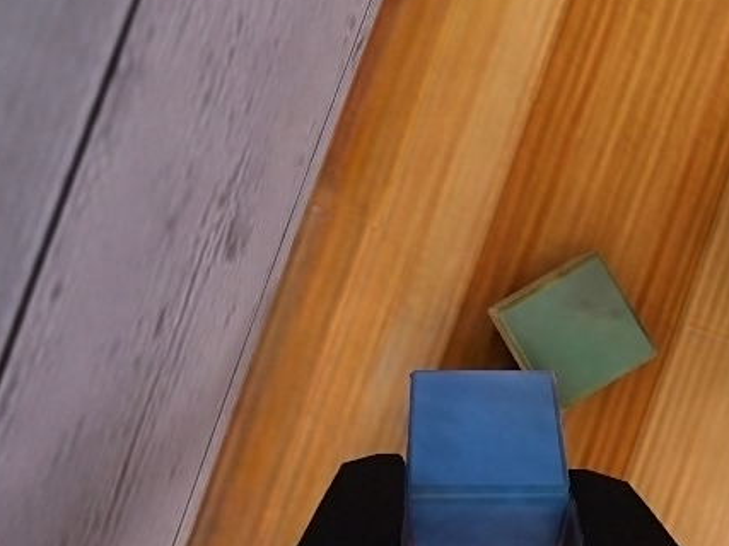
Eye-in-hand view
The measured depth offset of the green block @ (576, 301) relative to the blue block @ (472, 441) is 3.6 centimeters.
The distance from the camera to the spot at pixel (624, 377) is 19.8 centimeters.
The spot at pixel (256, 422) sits 20.9 centimeters from the camera.
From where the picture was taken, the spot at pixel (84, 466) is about 12.2 centimeters away.
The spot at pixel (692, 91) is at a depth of 19.9 centimeters.
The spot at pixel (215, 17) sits 11.1 centimeters from the camera.
